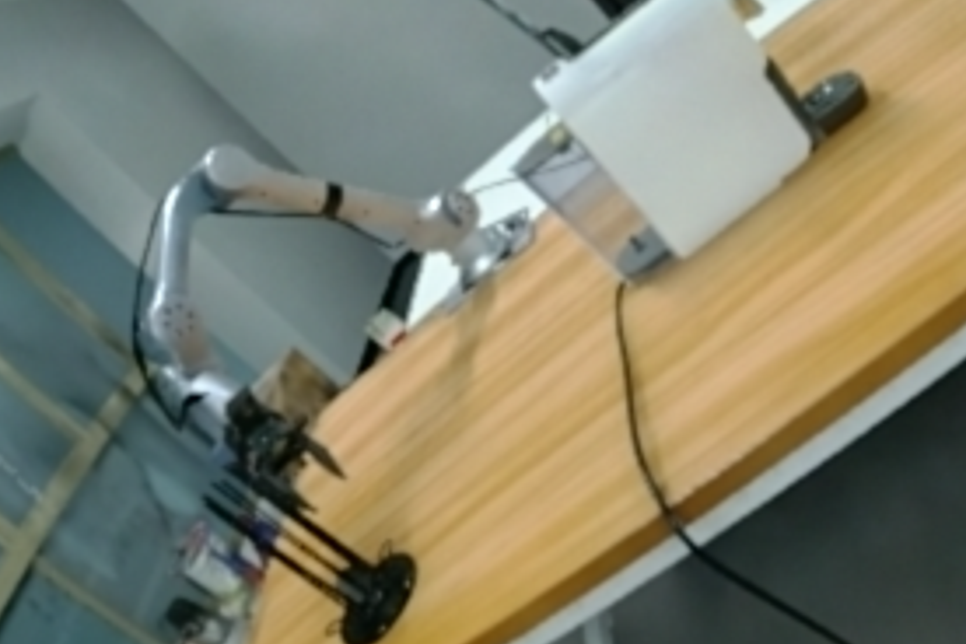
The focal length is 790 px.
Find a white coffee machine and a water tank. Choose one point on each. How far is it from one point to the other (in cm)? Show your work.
White coffee machine: at (684, 47), depth ≈ 65.5 cm
Water tank: at (561, 183), depth ≈ 71.5 cm
Offset across the image ≈ 16.0 cm
Depth offset = 71.5 - 65.5 = 6.0 cm
Straight-line distance = √(offset across the image² + depth offset²) = √(16.0² + 6.0²) = 17.1 cm
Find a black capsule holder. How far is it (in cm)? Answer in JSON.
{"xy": [386, 603], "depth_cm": 69.1}
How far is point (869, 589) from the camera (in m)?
1.260
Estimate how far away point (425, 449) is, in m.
0.897
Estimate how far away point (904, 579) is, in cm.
122.3
